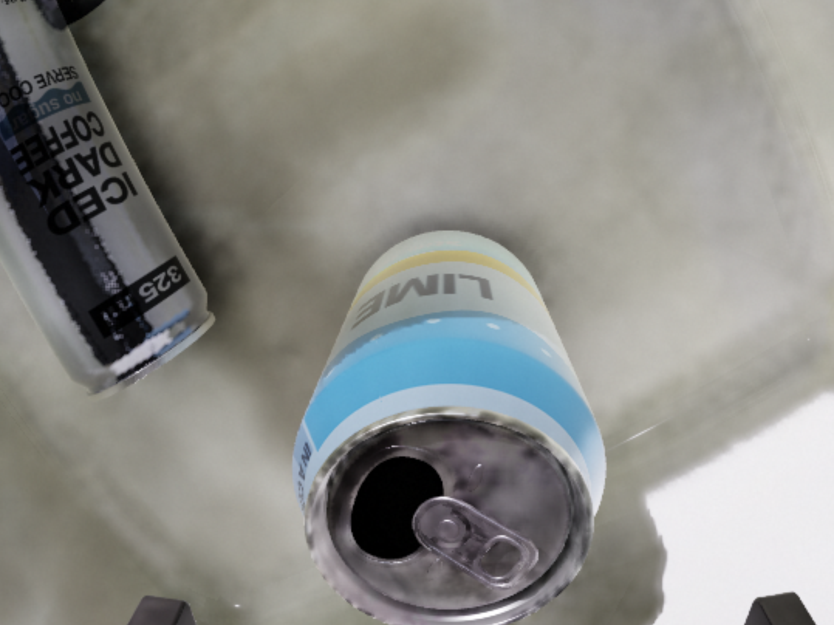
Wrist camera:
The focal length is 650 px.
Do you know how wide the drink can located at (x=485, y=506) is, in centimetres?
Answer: roughly 6.0 cm
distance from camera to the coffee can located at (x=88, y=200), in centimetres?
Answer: Depth: 17.0 cm.
